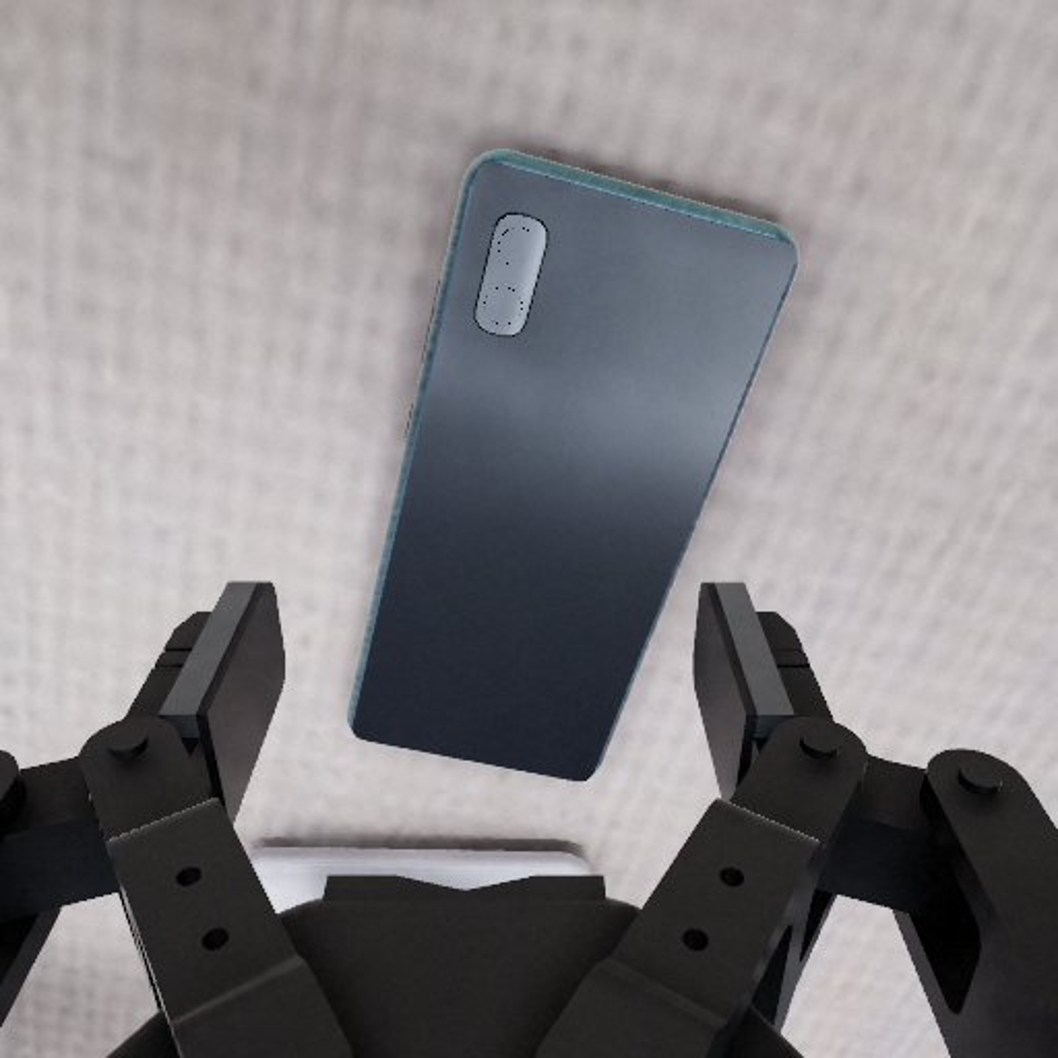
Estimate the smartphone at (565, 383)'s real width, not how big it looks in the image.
About 7.4 cm.
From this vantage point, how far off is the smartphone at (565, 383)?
About 21.9 cm.
